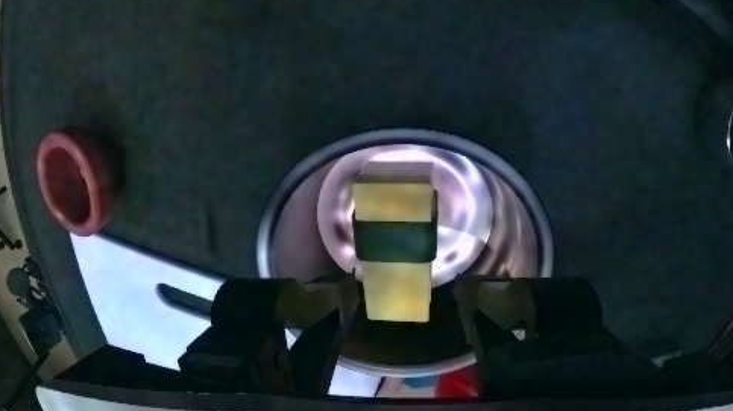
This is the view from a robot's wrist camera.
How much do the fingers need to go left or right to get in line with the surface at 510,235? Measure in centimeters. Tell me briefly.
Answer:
5.1 cm right, roughly.
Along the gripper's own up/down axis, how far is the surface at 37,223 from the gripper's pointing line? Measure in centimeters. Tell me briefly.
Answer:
Move 2.4 cm up.
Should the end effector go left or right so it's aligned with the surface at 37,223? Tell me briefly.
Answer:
Looks like left.
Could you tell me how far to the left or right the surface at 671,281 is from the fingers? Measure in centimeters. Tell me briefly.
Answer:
Approximately 20.4 cm right.
